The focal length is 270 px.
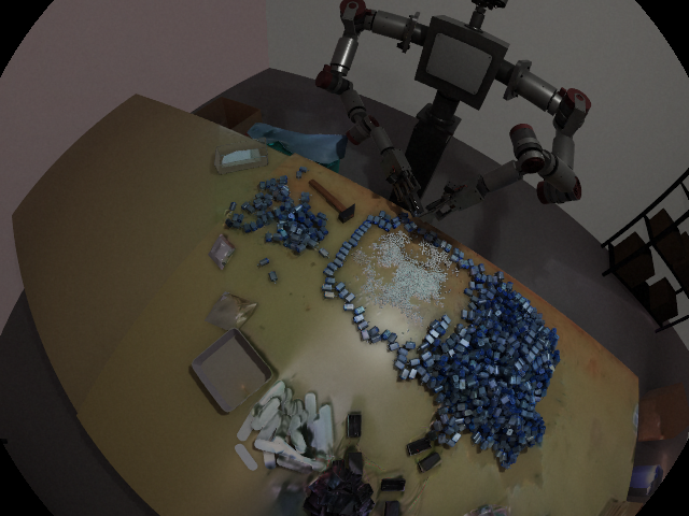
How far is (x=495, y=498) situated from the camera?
46.3cm

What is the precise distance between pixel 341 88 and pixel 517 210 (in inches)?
73.82

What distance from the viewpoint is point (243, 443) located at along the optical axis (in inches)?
20.37

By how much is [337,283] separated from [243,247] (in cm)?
29.9

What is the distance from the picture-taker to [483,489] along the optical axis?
0.48 m

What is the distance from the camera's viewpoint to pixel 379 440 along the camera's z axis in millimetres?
554

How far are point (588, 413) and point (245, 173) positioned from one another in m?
1.58

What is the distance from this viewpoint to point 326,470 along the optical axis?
495mm

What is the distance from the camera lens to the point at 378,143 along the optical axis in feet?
2.65

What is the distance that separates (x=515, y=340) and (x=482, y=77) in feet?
2.77

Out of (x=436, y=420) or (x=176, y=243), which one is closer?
(x=436, y=420)

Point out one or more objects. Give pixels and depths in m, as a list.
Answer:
- motor (304, 240): 0.748 m

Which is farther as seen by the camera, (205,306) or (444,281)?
(444,281)

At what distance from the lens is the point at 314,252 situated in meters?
0.78

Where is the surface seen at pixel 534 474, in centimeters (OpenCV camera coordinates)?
(59.6, 68.0, 48.9)

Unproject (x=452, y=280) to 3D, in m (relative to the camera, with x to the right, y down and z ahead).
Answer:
(0.331, 0.068, 0.774)

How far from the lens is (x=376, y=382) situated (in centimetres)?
62.4

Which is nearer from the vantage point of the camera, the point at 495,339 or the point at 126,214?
the point at 495,339
